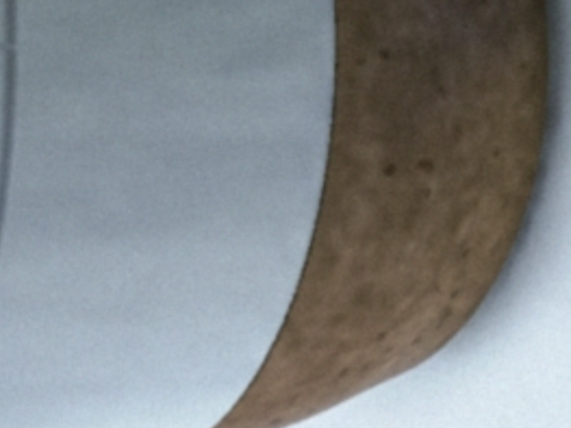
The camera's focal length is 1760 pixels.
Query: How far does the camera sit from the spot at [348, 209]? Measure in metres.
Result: Its depth is about 0.166 metres.
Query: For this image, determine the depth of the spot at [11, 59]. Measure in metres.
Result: It's 0.143 metres away.
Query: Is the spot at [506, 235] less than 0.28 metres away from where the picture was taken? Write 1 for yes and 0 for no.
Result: 1
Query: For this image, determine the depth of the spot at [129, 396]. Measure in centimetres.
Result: Roughly 16.6 centimetres.
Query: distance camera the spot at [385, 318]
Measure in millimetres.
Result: 178 millimetres from the camera.
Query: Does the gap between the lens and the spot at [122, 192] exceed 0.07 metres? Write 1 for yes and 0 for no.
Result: 1
